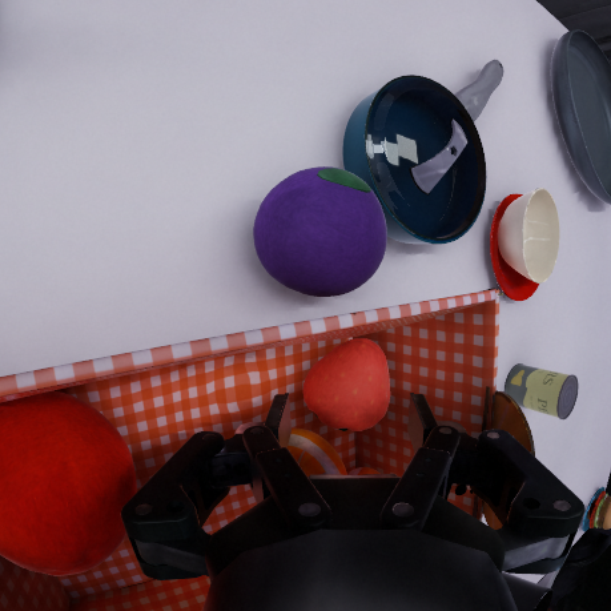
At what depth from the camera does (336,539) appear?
2.42 inches

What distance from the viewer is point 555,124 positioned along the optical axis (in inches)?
14.42

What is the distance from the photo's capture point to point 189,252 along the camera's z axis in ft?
0.65

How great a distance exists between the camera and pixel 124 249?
0.599 ft

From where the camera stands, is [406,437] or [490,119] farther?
[490,119]

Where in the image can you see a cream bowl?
[529,225]

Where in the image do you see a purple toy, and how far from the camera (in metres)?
(334, 229), 0.170 metres

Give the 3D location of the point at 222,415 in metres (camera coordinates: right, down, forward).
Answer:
(-0.045, 0.059, 0.205)

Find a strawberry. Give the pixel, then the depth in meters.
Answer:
(360, 396), 0.188 meters

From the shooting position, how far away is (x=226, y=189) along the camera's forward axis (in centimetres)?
20.5

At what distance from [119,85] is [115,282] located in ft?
0.34

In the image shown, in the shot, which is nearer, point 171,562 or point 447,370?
point 171,562

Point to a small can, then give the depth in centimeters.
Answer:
(542, 386), 30.9 centimeters

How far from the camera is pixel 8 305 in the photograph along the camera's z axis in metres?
0.16

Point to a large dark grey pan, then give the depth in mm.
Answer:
[610, 133], 444 mm

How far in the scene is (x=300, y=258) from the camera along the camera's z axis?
6.84 inches

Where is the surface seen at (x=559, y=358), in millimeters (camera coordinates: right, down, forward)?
(300, 61, 402)

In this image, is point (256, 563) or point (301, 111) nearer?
point (256, 563)

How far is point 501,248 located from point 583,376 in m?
0.30

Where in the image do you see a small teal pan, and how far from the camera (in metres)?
(356, 128), 0.217 metres

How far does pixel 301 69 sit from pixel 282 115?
36mm

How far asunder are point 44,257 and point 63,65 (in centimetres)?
9.9

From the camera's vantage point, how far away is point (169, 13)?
0.17 metres
